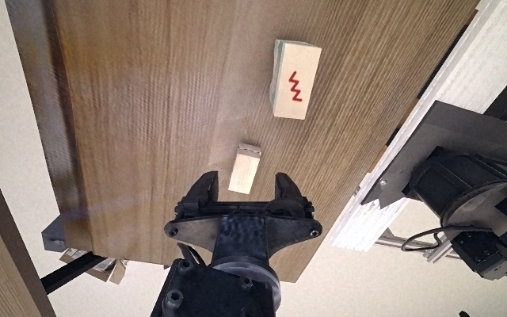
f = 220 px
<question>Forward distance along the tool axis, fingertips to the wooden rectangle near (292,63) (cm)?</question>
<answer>about 1.4 cm</answer>
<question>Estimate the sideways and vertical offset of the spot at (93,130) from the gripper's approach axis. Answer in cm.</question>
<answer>left: 20.5 cm, then up: 2.4 cm</answer>
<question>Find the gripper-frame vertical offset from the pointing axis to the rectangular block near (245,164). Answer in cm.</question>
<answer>down: 1.5 cm</answer>
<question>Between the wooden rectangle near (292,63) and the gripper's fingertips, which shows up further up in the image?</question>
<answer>the wooden rectangle near (292,63)</answer>
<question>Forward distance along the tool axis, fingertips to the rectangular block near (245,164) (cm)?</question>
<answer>about 7.7 cm</answer>
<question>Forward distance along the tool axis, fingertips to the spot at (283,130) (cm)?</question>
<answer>about 10.2 cm</answer>
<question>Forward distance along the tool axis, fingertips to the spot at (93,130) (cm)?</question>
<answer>about 9.9 cm</answer>
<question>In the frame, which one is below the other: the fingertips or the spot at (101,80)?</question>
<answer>the fingertips</answer>
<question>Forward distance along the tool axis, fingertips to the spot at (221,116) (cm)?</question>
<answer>about 9.8 cm</answer>
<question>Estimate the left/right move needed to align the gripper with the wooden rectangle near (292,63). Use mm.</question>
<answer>right: 38 mm</answer>
